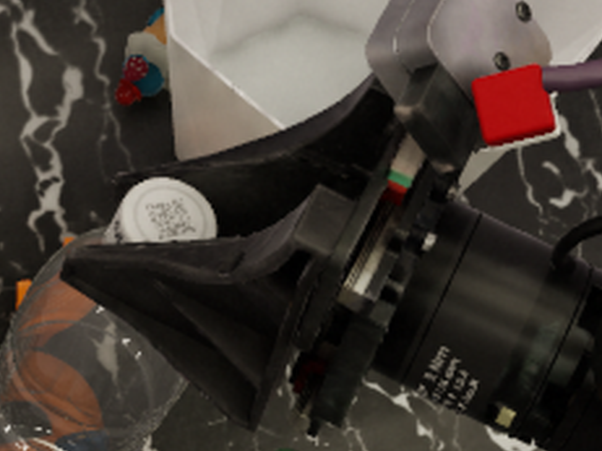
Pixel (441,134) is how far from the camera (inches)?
19.9 inches
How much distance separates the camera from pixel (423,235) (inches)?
21.8 inches
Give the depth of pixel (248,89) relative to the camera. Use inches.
46.9 inches
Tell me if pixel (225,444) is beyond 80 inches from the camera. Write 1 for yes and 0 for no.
0
